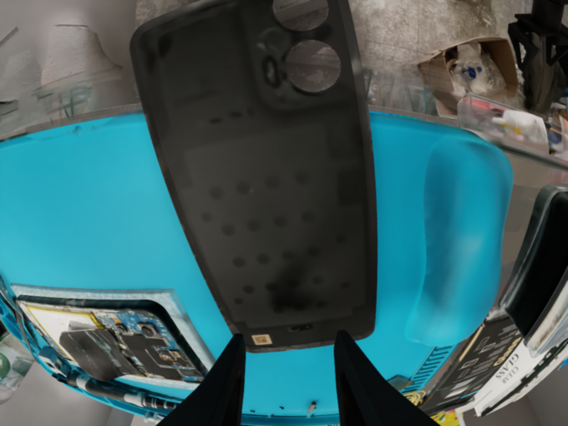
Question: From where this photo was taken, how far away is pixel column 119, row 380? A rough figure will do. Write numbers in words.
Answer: eighteen centimetres

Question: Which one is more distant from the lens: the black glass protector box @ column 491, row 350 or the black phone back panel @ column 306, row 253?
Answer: the black glass protector box

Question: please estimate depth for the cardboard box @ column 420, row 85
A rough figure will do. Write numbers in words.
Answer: one hundred six centimetres

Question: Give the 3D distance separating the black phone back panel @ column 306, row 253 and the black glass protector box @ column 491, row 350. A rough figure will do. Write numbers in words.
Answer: twenty centimetres

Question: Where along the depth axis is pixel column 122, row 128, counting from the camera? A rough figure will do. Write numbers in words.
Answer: eight centimetres

